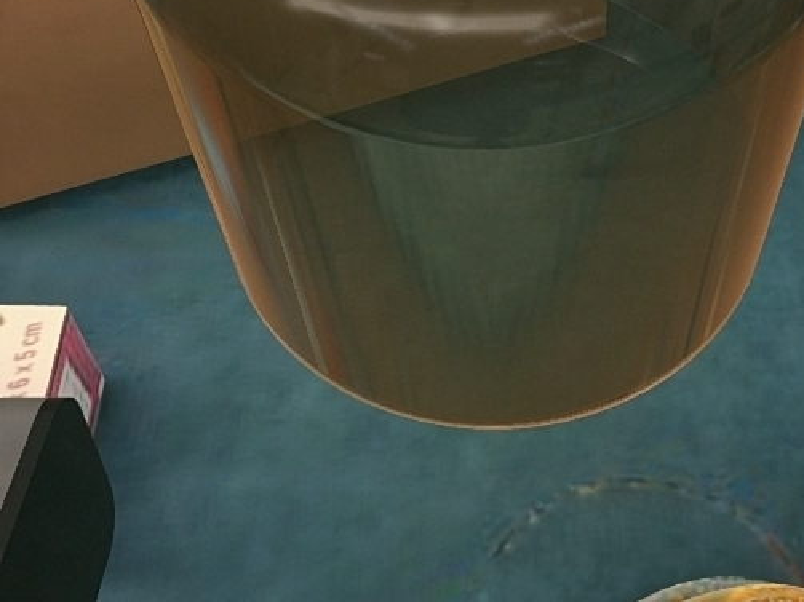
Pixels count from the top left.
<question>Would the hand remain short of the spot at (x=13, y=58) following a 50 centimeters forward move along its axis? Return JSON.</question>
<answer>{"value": false}</answer>
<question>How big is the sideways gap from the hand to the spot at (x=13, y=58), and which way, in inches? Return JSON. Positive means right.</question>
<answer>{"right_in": -5.6}</answer>
